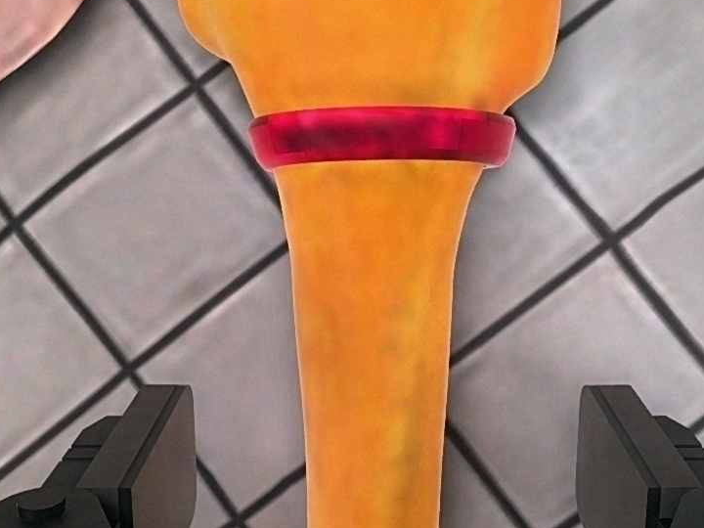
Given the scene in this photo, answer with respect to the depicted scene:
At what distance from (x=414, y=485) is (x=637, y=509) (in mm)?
50

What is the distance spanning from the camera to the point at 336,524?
0.545 ft

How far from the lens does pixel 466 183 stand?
0.163m

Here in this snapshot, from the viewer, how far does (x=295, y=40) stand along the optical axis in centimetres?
15.1

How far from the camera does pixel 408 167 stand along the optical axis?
15.5 cm

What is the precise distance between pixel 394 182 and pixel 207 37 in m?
0.044

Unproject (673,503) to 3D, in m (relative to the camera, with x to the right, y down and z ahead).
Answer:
(0.038, 0.028, 0.117)

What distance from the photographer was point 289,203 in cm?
16.5

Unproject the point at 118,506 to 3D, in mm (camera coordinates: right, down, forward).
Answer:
(-27, 28, 119)

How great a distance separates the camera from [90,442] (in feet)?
0.460

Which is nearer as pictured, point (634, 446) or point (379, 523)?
point (634, 446)

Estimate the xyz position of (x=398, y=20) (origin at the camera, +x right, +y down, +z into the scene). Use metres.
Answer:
(0.007, -0.036, 0.148)

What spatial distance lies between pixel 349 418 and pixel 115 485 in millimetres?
53

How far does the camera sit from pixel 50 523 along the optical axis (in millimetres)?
108

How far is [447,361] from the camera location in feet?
0.554

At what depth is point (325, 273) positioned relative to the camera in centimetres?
16.3

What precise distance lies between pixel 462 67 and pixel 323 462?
6.9cm

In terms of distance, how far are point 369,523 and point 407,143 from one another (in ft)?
0.204

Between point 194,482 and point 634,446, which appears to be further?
point 194,482
